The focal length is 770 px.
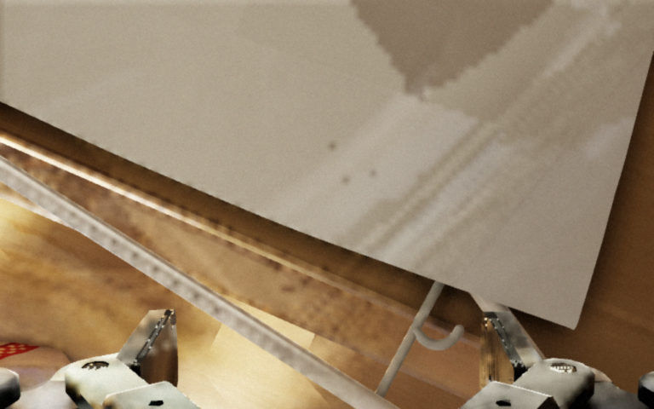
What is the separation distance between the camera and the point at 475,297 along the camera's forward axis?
9.95 inches

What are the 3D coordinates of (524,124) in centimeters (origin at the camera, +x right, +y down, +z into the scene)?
(6.7, -2.7, 26.2)

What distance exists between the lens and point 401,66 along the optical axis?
0.269m

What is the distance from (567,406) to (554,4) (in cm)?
18.3

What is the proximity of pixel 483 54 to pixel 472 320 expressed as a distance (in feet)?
0.303

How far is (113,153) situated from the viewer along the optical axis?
0.273m

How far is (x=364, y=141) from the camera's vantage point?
0.262 m

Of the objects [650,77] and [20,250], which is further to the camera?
[20,250]

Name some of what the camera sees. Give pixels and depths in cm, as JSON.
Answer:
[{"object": "long thin strip", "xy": [133, 249], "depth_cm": 25.7}]

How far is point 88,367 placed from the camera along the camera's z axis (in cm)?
14.9

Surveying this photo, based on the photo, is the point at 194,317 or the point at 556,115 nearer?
the point at 556,115

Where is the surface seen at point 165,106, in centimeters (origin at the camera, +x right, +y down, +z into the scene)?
(-5.6, -3.4, 27.0)

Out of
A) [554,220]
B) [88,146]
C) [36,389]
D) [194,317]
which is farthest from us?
[194,317]

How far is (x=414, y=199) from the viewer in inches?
10.11

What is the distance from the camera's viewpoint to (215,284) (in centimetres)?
32.5

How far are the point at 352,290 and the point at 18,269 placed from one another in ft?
1.700

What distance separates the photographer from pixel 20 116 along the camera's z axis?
0.277 m

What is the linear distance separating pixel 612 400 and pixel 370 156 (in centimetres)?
13.0
